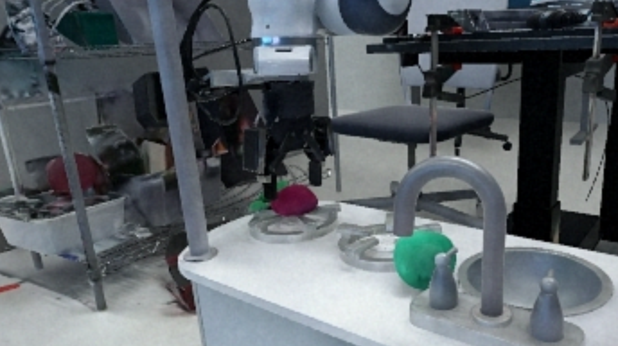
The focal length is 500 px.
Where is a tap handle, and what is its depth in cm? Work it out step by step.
Pixel: (439, 296)
Endpoints: (442, 252), (442, 309)
Span in the image = 309 - 252 = 57 px
True span: about 5.4 cm
Distance from the camera = focal length * true span / span in the image = 500 * 5.4 / 57 = 47.4 cm
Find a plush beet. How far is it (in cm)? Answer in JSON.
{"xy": [295, 199], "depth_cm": 71.1}
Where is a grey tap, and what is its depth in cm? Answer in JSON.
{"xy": [405, 217], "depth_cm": 44.9}
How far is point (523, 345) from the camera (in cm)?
41.5
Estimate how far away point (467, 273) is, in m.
0.580
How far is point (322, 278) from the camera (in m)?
0.579
